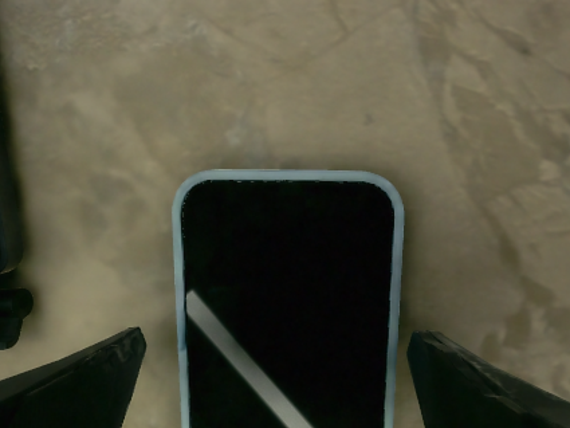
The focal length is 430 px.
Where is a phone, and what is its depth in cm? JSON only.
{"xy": [240, 242], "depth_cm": 14.1}
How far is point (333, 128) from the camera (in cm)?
14.7
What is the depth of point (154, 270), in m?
0.159
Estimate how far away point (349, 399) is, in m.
0.150
